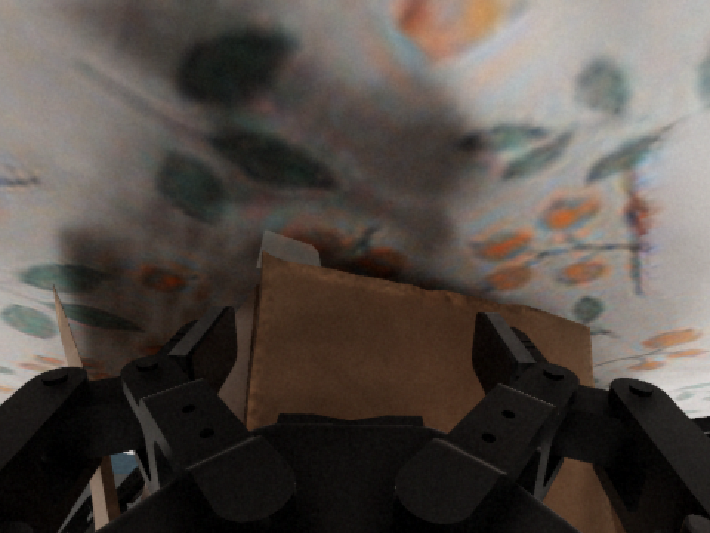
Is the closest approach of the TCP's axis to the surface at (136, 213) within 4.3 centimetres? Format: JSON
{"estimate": false}

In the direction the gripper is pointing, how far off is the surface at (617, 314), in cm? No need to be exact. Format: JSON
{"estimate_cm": 6}

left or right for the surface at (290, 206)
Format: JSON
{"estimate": "left"}

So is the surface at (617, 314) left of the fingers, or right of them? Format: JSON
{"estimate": "right"}

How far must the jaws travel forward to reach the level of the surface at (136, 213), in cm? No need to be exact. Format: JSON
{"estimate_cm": 1}

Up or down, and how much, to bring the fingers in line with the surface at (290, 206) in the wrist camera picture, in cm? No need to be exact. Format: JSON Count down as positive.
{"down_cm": -4}

